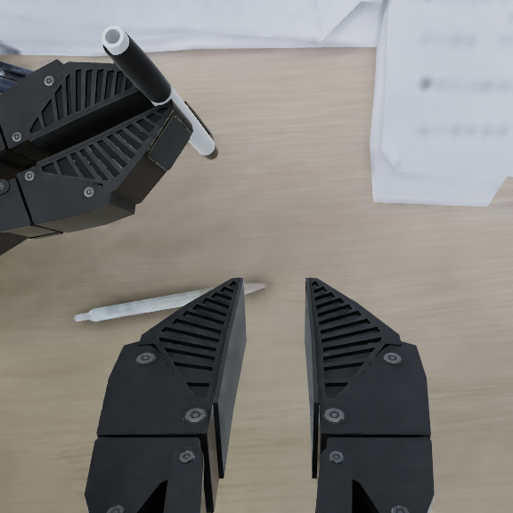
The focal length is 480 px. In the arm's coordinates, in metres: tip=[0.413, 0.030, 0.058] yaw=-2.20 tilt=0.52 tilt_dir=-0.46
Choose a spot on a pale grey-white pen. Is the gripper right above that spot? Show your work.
Pale grey-white pen: at (152, 307)
Where the gripper would land: (304, 308)
Error right in the image ≈ -0.104 m
Error up in the image ≈ 0.001 m
Image right, in the arm's axes = (cos(yaw), sin(yaw)) = (cos(-2.20), sin(-2.20)) = (-0.589, -0.808)
Image up, in the arm's axes = (-sin(yaw), cos(yaw)) = (0.808, -0.589)
Move = error right × image right + error up × image up = -0.104 × (-0.589, -0.808) + 0.001 × (0.808, -0.589) = (0.062, 0.083) m
New position = tip + move = (0.413, 0.030) + (0.062, 0.083) = (0.475, 0.113) m
Length of the move = √(0.062² + 0.083²) = 0.104 m
Lined up (within 0.02 m)? 0.104 ≥ 0.02, so no
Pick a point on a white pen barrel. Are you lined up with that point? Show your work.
White pen barrel: at (199, 134)
Where the gripper would land: (304, 308)
Error right in the image ≈ -0.046 m
Error up in the image ≈ 0.088 m
Image right, in the arm's axes = (cos(yaw), sin(yaw)) = (cos(-2.20), sin(-2.20)) = (-0.589, -0.808)
Image up, in the arm's axes = (-sin(yaw), cos(yaw)) = (0.808, -0.589)
Move = error right × image right + error up × image up = -0.046 × (-0.589, -0.808) + 0.088 × (0.808, -0.589) = (0.098, -0.015) m
New position = tip + move = (0.413, 0.030) + (0.098, -0.015) = (0.511, 0.015) m
Length of the move = √(0.098² + (-0.015)²) = 0.099 m
Lined up (within 0.02 m)? 0.099 ≥ 0.02, so no
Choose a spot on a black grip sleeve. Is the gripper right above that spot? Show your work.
Black grip sleeve: at (129, 66)
Where the gripper would land: (304, 308)
Error right in the image ≈ -0.049 m
Error up in the image ≈ 0.086 m
Image right, in the arm's axes = (cos(yaw), sin(yaw)) = (cos(-2.20), sin(-2.20)) = (-0.589, -0.808)
Image up, in the arm's axes = (-sin(yaw), cos(yaw)) = (0.808, -0.589)
Move = error right × image right + error up × image up = -0.049 × (-0.589, -0.808) + 0.086 × (0.808, -0.589) = (0.098, -0.011) m
New position = tip + move = (0.413, 0.030) + (0.098, -0.011) = (0.511, 0.019) m
Length of the move = √(0.098² + (-0.011)²) = 0.099 m
Lined up (within 0.02 m)? 0.099 ≥ 0.02, so no
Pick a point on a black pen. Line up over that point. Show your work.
Black pen: at (4, 69)
Where the gripper would land: (304, 308)
Error right in the image ≈ -0.223 m
Error up in the image ≈ 0.178 m
Image right, in the arm's axes = (cos(yaw), sin(yaw)) = (cos(-2.20), sin(-2.20)) = (-0.589, -0.808)
Image up, in the arm's axes = (-sin(yaw), cos(yaw)) = (0.808, -0.589)
Move = error right × image right + error up × image up = -0.223 × (-0.589, -0.808) + 0.178 × (0.808, -0.589) = (0.275, 0.075) m
New position = tip + move = (0.413, 0.030) + (0.275, 0.075) = (0.688, 0.105) m
Length of the move = √(0.275² + 0.075²) = 0.285 m
Lined up to begin with (within 0.02 m)? 0.285 ≥ 0.02, so no
